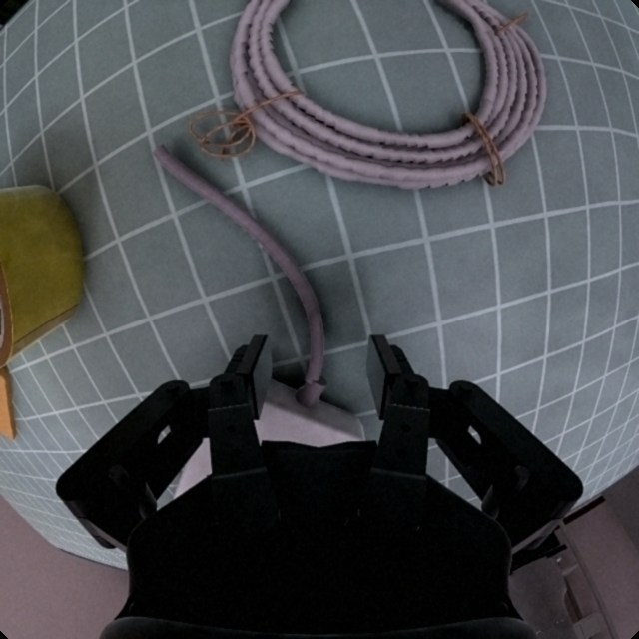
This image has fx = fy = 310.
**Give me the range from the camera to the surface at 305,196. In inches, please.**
5.3 in.

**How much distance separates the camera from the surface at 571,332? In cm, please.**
16.2 cm.

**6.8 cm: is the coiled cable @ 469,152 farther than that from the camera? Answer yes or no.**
Yes.

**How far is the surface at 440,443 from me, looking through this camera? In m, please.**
0.100 m.

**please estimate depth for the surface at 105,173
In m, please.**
0.126 m.

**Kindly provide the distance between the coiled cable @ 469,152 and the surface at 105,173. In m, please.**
0.186 m.

